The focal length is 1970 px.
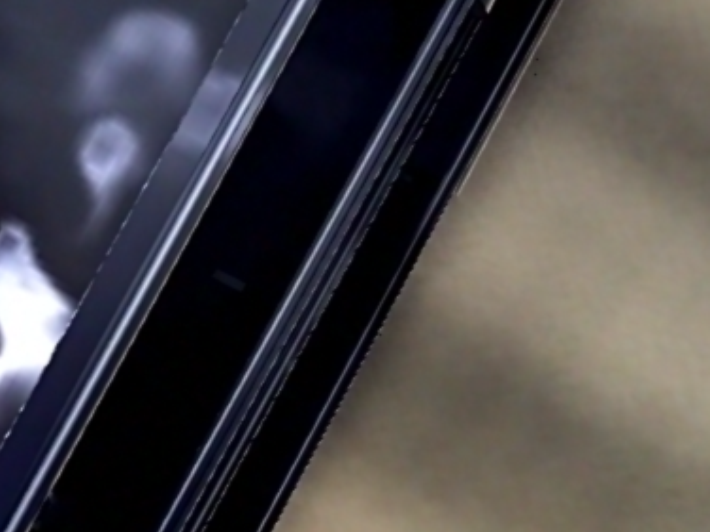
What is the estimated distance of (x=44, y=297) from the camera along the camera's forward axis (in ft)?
0.694

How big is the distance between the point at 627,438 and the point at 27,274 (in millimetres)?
201

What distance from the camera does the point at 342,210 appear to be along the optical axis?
0.745ft

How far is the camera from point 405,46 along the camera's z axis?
0.900 ft

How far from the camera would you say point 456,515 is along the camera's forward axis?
388 mm

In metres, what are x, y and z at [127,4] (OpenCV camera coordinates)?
(-0.025, -0.029, 0.217)

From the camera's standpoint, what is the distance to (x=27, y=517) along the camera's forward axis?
148mm

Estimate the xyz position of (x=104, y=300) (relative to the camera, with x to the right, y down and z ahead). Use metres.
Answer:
(-0.019, 0.003, 0.151)

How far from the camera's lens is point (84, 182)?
214 millimetres

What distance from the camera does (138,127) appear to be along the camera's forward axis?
0.704 feet

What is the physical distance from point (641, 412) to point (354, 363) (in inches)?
2.85

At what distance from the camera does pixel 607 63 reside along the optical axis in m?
0.404

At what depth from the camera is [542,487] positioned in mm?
388

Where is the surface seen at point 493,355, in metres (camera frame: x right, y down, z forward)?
(0.027, 0.018, 0.393)

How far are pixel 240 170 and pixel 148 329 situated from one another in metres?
0.026
